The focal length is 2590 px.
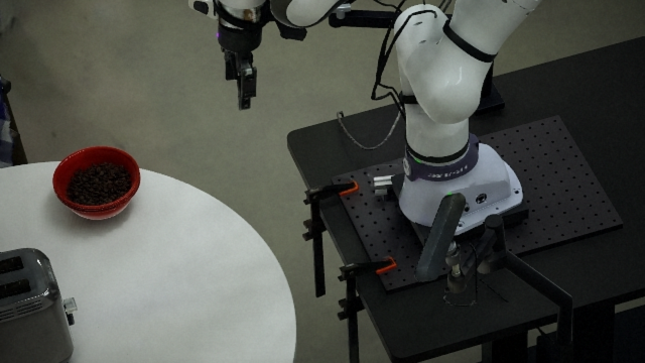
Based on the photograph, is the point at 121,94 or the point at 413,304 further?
the point at 121,94

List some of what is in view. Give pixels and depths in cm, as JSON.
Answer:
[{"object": "red bowl", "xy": [71, 164], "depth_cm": 496.3}]

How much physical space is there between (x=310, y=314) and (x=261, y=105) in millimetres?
683

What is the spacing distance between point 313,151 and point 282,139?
1252mm

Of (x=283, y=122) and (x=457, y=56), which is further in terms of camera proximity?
(x=283, y=122)

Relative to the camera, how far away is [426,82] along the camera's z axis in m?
4.379

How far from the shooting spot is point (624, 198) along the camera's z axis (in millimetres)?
4763

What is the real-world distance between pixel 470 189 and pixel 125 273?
0.685 meters

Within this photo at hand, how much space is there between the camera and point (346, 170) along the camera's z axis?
4.842 meters

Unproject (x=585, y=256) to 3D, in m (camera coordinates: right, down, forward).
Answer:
(0.472, 0.135, 4.664)

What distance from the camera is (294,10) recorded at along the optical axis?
4.223 m

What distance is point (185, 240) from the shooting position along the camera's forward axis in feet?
16.025

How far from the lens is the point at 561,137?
4.862 m

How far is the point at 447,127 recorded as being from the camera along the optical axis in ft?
14.796

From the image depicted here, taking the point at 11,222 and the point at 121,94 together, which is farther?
the point at 121,94

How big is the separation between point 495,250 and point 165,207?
83.8 centimetres

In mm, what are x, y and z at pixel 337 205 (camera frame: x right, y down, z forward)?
(27, 44, 4780)

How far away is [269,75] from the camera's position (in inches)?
247.60
